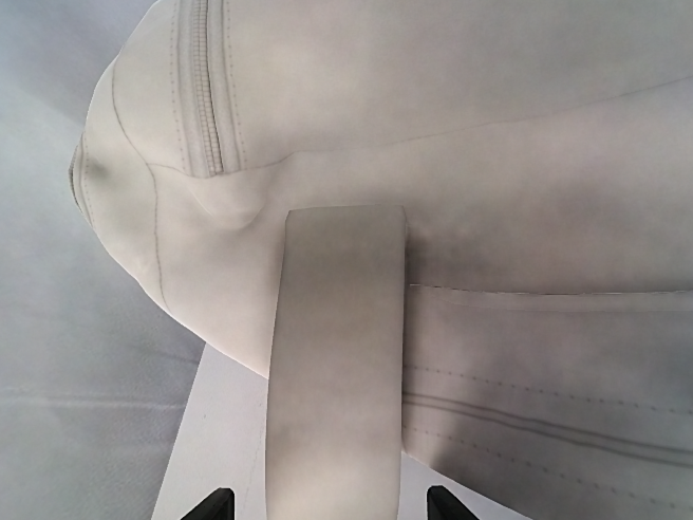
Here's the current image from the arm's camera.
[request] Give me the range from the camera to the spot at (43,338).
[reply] 233 mm
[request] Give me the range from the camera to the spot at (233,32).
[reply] 114 mm
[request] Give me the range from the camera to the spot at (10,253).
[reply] 223 mm
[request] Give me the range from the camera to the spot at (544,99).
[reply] 105 mm
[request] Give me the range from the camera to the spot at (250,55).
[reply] 116 mm
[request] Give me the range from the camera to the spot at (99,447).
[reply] 255 mm
